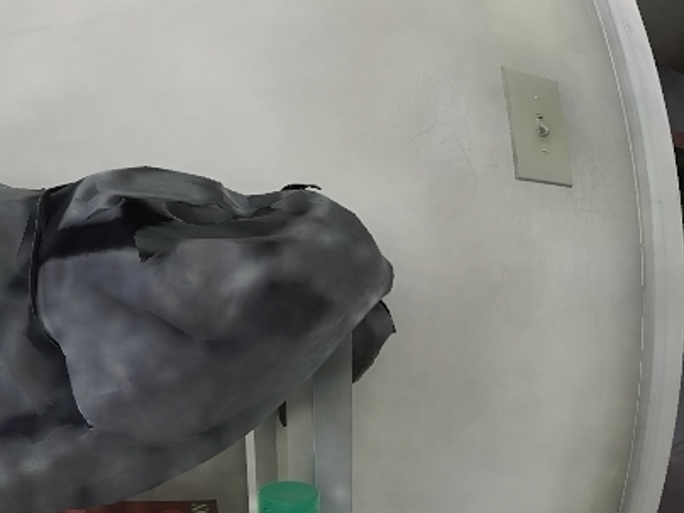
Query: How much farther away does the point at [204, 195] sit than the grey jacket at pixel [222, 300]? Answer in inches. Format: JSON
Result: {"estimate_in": 1.8}
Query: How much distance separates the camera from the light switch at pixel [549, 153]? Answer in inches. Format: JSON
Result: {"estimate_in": 16.8}
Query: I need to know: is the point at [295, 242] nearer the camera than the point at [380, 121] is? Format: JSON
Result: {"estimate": true}
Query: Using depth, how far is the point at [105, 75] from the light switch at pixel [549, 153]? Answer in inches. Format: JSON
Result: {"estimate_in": 17.1}
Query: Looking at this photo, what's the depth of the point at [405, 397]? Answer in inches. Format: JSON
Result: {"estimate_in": 14.6}
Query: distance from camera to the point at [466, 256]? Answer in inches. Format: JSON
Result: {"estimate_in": 15.6}
